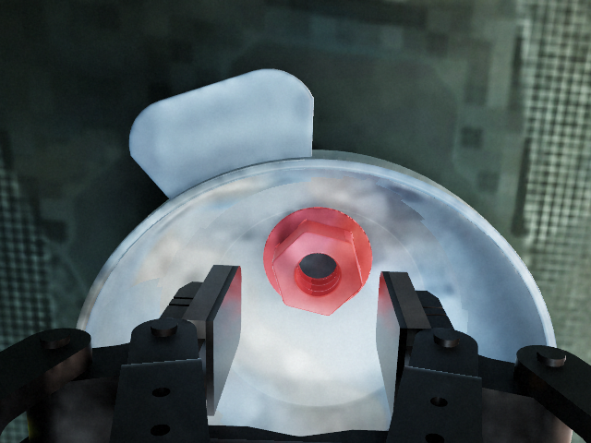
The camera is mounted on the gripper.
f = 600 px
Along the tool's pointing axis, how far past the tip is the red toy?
~25 mm

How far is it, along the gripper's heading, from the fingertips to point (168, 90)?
~33 mm

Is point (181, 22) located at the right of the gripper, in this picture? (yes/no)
no

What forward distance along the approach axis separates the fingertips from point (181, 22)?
~32 mm

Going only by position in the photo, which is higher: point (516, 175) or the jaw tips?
point (516, 175)

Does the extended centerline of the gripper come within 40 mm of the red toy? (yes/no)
yes

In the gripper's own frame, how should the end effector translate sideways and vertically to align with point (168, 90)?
left: 41 mm, up: 54 mm

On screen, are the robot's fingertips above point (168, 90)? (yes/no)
no

